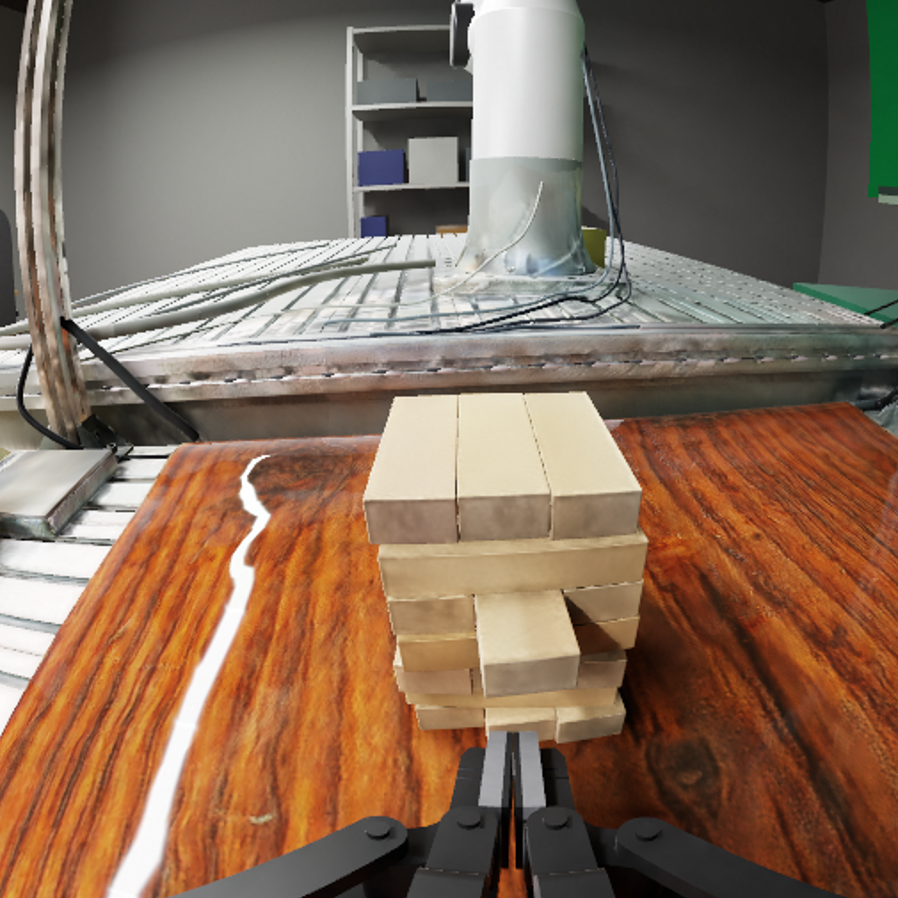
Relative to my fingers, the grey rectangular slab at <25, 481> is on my left.
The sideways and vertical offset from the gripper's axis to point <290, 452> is 6.4 in to the left and 3.0 in up.
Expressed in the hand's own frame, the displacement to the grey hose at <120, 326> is 12.9 in to the left, 6.9 in up and 8.8 in forward.
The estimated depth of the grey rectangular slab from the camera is 10.9 in.
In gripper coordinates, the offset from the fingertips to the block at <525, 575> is 0.1 in to the right, 2.2 in up and 0.6 in forward.
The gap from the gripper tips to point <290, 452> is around 11.8 in.
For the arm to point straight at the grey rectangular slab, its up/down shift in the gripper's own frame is 1.9 in up.
